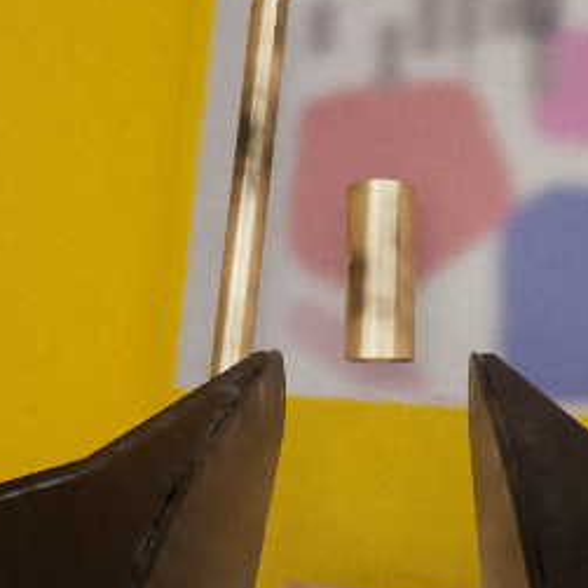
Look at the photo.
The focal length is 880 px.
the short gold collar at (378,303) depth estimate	0.10 m
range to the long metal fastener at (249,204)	0.11 m
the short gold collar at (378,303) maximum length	0.02 m
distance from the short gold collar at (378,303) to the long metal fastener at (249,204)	0.02 m
